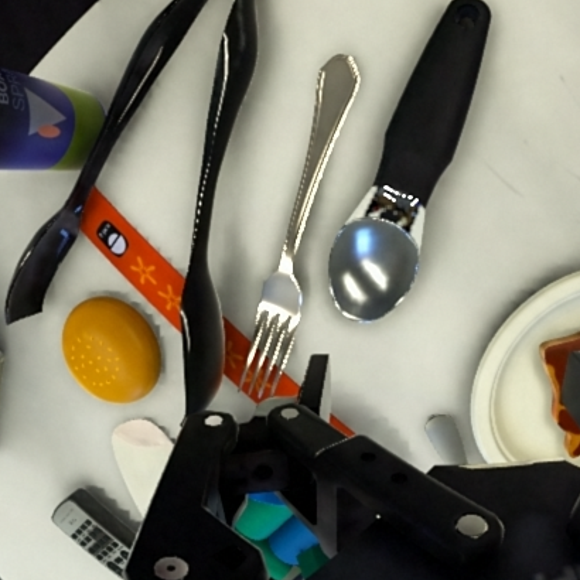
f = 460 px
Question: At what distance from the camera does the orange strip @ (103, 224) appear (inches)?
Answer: The orange strip @ (103, 224) appears at a camera distance of 10.4 in.

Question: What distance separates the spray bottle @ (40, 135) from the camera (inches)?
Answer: In camera coordinates, the spray bottle @ (40, 135) has a depth of 7.8 in.

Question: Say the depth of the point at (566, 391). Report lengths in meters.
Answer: Measured from the camera, the point at (566, 391) is 0.141 m away.

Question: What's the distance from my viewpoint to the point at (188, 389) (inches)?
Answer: The distance from the camera to the point at (188, 389) is 8.9 in.

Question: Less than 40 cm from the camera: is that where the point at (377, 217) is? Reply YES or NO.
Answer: YES

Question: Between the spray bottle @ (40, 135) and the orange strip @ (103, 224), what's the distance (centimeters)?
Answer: The orange strip @ (103, 224) lies at a distance from the spray bottle @ (40, 135) of about 7.7 cm.

